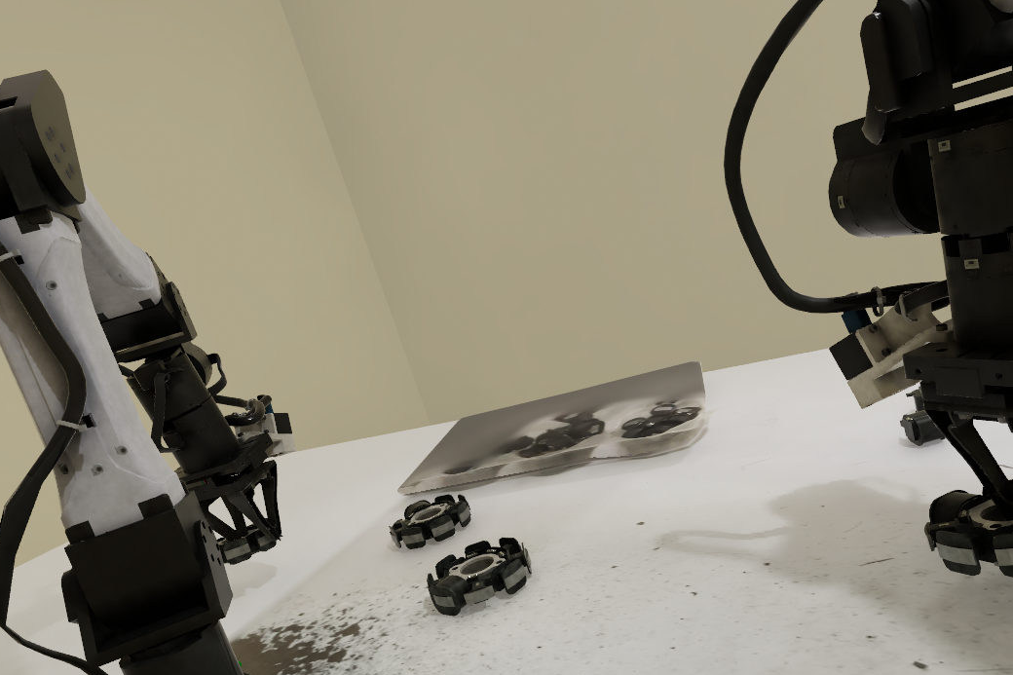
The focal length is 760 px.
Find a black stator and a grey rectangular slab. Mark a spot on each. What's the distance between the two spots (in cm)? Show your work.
Black stator: pixel (488, 573), depth ~ 60.1 cm
Grey rectangular slab: pixel (570, 439), depth ~ 88.9 cm
Gap in the image plane ~ 11.8 cm
Depth gap = 88.9 - 60.1 = 28.8 cm
Total distance = sqrt(gap in the image plane**2 + depth gap**2) = sqrt(11.8**2 + 28.8**2) = 31.1 cm
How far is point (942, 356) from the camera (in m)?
0.380
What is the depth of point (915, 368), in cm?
39.3
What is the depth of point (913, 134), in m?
0.404
